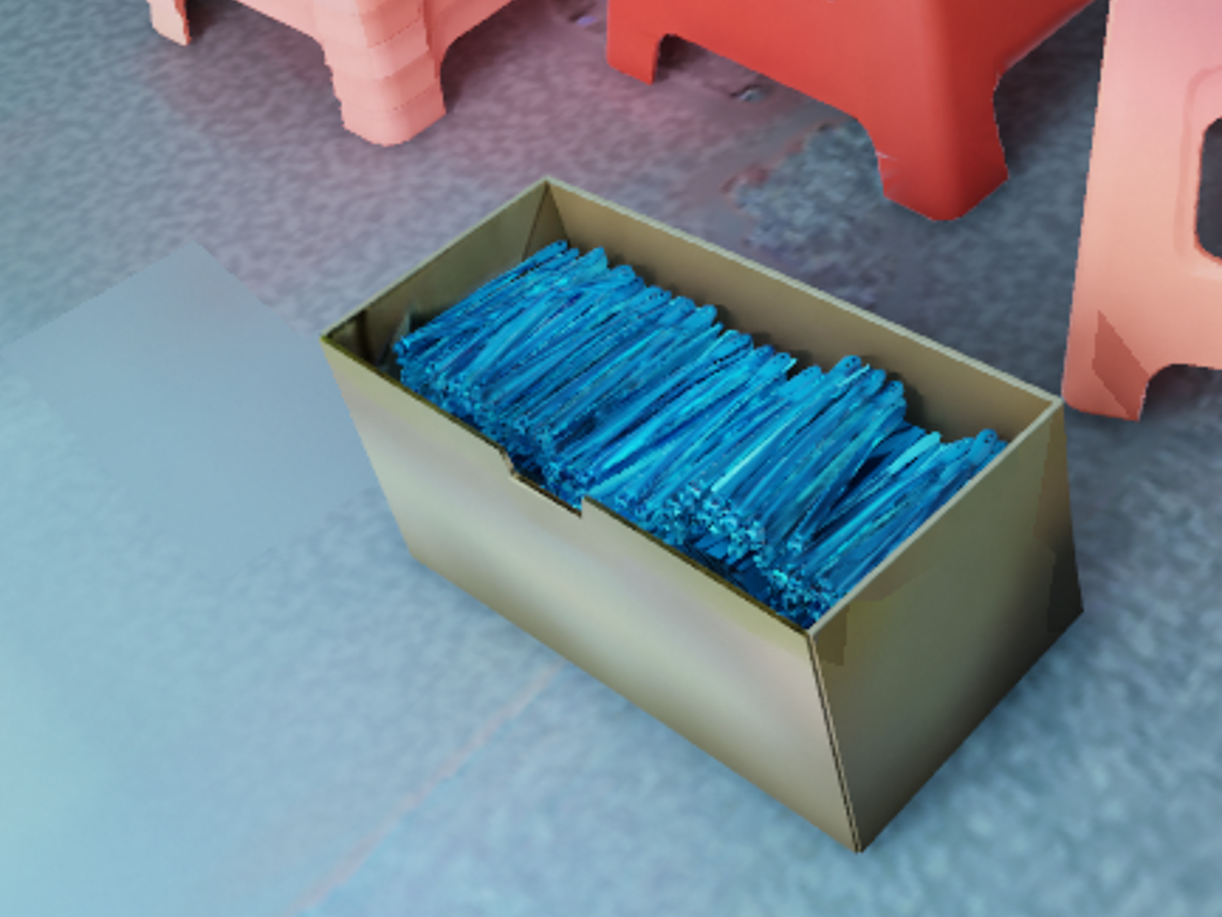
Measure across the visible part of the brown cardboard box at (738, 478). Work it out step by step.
Physical span ≈ 39.3 cm
Edges: (418, 264), (1027, 672)
Span in pixels = √((1027 - 418)² + (672 - 264)²) = 733 px
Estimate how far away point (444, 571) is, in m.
1.582
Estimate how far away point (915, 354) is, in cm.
143.9
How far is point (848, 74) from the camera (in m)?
1.763
